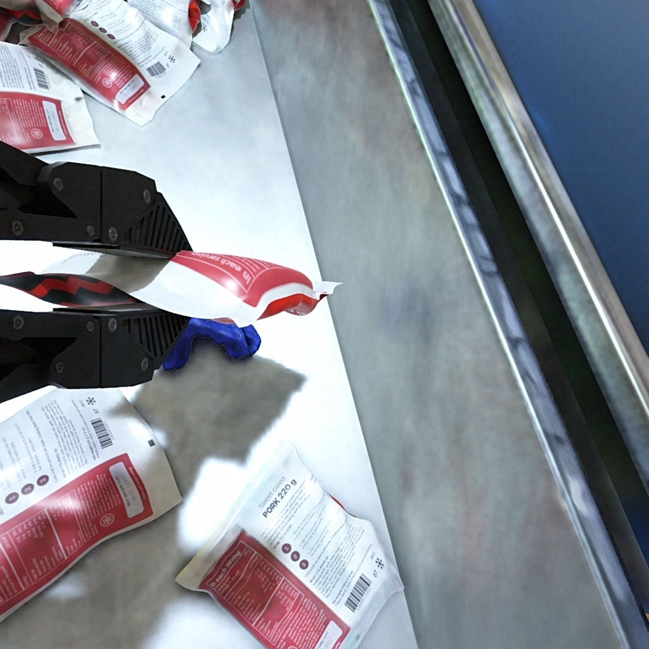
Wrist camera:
Of the packet at pixel column 118, row 52 and pixel column 4, row 196, the one in front from the camera's view is pixel column 4, row 196.
The distance from the camera to pixel column 181, row 328 is 189 mm.
The camera is separated from pixel column 493, row 570 by 285 mm.
The camera is separated from pixel column 379, row 128 by 351 mm.
Seen from the camera, pixel column 309, row 418 lies at a depth of 435 mm.
In the real scene, pixel column 181, row 328 and pixel column 261, row 280 are separated by 46 mm, point to point.
Along the camera's viewing axis, pixel column 512, row 166 is 250 mm out.
The camera is separated from pixel column 261, row 280 by 180 mm.
